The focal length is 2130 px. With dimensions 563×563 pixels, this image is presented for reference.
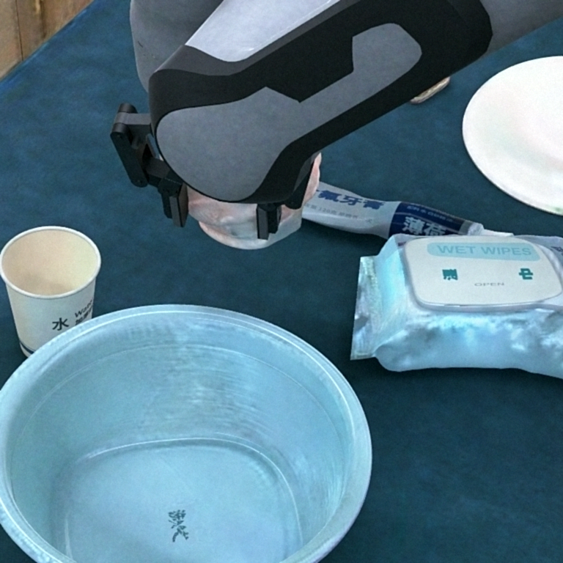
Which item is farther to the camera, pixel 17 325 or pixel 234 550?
pixel 17 325

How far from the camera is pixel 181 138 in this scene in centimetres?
114.7

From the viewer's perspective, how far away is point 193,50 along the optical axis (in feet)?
3.768

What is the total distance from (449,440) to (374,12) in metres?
0.598

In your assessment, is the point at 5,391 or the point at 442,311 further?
the point at 442,311

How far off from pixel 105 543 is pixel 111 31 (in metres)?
0.571

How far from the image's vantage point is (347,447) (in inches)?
56.80

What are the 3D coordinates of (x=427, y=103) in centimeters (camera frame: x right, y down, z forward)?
(12.5, -15.3, 183.0)

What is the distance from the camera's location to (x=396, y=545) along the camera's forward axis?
1.494 metres

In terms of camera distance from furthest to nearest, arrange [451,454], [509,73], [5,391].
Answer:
1. [509,73]
2. [451,454]
3. [5,391]

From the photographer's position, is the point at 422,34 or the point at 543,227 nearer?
the point at 422,34

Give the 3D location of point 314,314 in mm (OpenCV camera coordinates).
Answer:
(26, 25, 1649)

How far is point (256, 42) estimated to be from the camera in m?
1.140

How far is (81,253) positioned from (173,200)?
0.172 metres

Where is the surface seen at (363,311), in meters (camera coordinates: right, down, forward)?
(0.062, 0.023, 1.612)

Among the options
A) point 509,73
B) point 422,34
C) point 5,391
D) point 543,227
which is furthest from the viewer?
point 509,73

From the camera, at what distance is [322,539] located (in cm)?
137.6

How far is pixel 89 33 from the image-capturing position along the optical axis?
1.881 m

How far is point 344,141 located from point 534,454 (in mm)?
365

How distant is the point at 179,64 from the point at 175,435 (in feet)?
1.543

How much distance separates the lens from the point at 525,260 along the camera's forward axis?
5.229ft

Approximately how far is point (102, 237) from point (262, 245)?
0.251 meters

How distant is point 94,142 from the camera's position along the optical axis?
1780 mm
